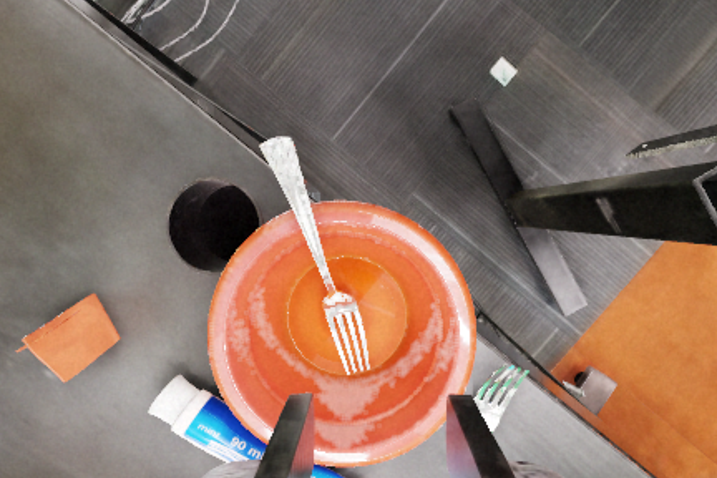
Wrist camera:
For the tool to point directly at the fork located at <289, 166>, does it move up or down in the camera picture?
up
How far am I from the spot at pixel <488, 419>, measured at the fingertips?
22.6 cm
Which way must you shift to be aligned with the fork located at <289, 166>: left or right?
left
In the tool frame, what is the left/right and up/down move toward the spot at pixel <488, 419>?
9.2 cm right, 10.3 cm down
